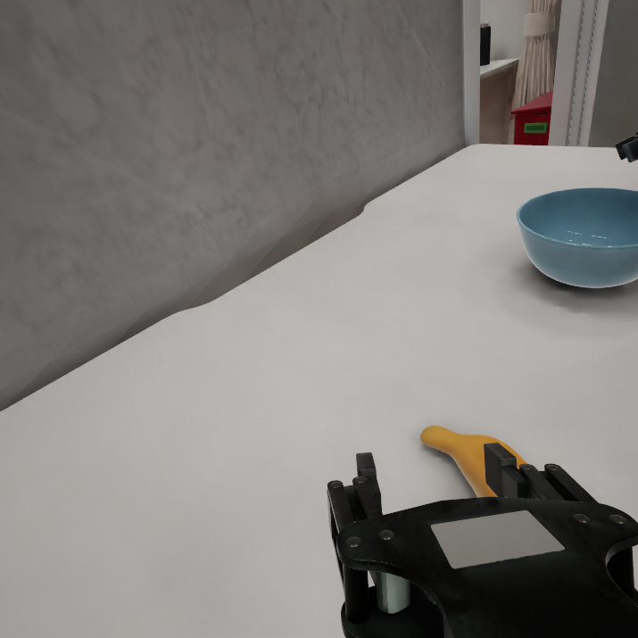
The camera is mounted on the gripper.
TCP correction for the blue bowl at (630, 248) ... Right by 217 millimetres, up by 122 millimetres.
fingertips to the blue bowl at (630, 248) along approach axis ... 151 millimetres.
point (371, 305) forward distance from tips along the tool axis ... 282 millimetres.
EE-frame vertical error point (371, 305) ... Up by 69 millimetres.
